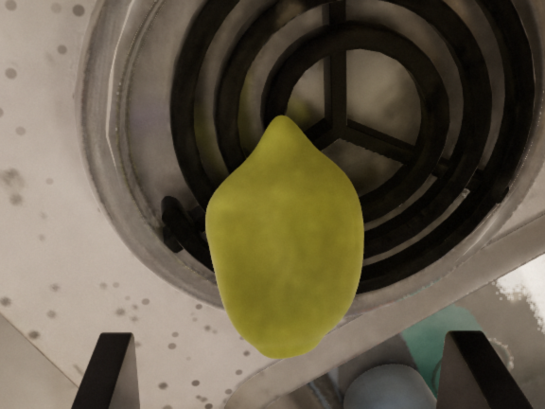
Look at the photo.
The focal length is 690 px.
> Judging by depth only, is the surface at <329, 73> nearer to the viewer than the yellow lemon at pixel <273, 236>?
Nope
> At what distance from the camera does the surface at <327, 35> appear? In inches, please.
6 in
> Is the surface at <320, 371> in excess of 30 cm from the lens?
Nope
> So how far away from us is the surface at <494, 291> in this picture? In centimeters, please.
33 cm
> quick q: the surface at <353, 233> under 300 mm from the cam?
Yep
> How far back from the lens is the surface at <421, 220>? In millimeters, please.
195 mm
